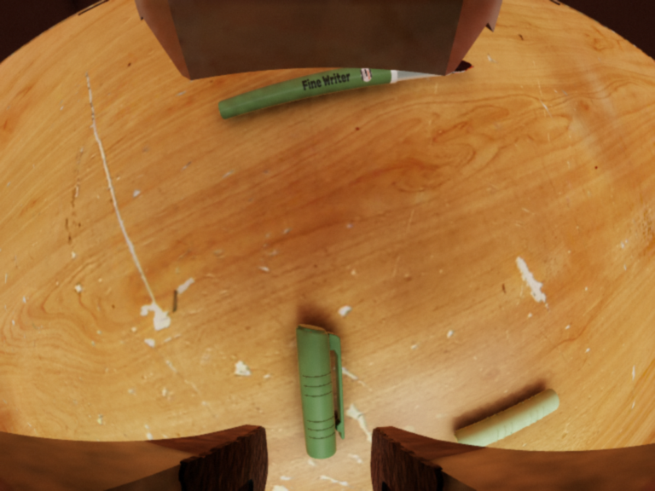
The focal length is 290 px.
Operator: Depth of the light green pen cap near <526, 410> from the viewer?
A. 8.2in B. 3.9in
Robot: B
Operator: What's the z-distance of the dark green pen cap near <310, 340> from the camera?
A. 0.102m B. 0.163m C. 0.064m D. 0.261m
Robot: A
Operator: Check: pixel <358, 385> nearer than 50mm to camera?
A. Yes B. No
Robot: B
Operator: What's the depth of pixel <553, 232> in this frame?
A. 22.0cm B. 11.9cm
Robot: B
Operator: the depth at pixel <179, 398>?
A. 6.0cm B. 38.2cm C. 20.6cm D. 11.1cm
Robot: D
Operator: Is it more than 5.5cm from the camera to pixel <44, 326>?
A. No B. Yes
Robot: B
